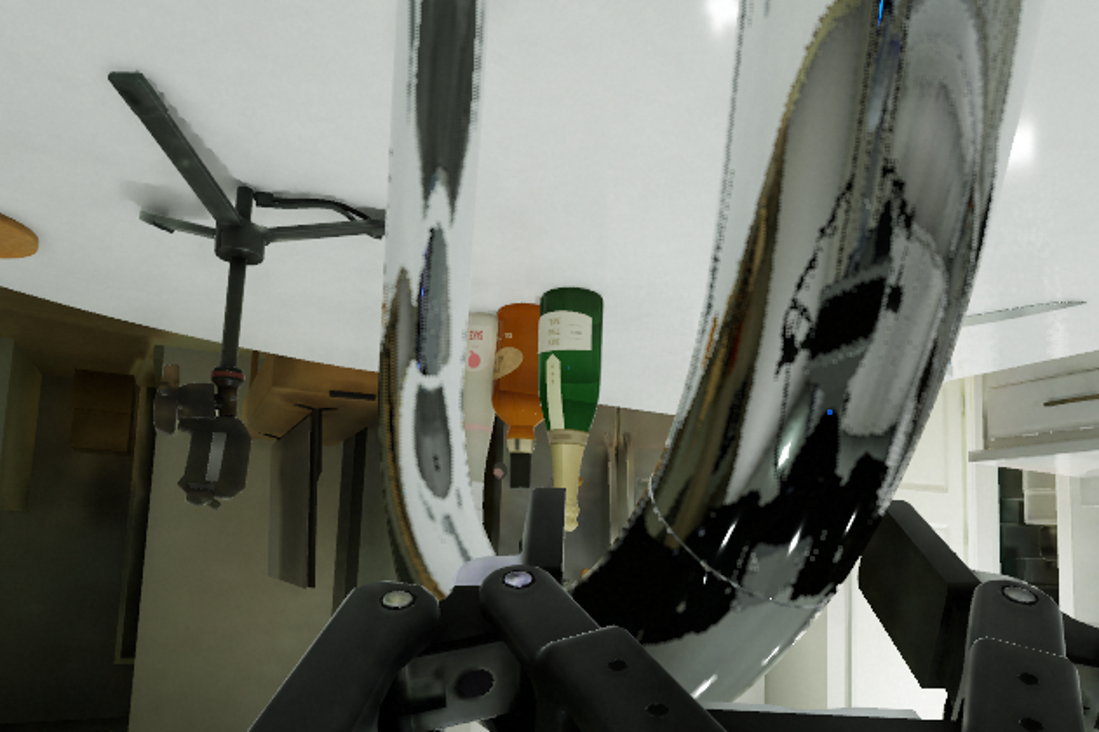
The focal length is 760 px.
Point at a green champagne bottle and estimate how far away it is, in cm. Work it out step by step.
Location: (559, 370)
Endpoints: (541, 408), (595, 410)
Apparent size = sqrt((595 - 541)**2 + (410 - 408)**2) = 54 px
Physical size ~ 7.1 cm
Distance from the camera = focal length * physical size / apparent size = 760 * 7.1 / 54 = 99.9 cm
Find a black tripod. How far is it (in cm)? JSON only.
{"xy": [229, 448], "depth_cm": 70.9}
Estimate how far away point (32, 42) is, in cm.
54.2
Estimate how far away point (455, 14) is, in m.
0.291
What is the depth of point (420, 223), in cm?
28.1
